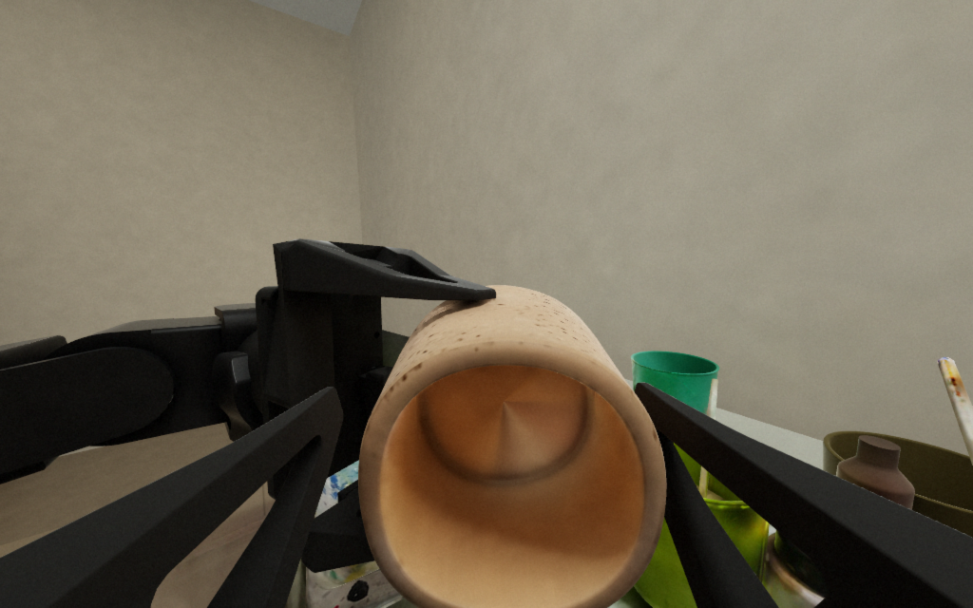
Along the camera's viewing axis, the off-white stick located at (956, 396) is 16 cm out.
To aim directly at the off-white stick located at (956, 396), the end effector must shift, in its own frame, down.
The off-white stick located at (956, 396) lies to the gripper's right.
